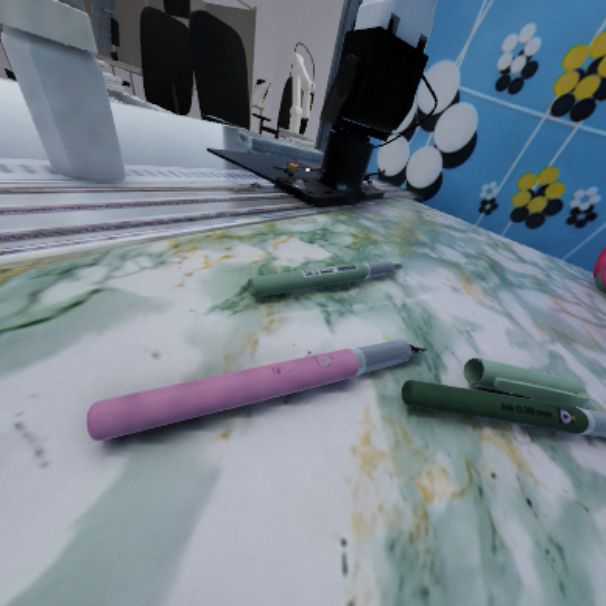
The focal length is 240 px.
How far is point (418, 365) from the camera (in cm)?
11.6
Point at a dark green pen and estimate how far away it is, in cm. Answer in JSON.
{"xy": [544, 412], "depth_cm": 9.8}
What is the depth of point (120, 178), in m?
0.186
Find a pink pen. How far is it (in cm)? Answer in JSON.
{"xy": [173, 402], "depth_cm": 6.5}
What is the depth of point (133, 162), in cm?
22.9
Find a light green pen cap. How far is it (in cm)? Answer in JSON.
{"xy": [497, 374], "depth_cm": 10.7}
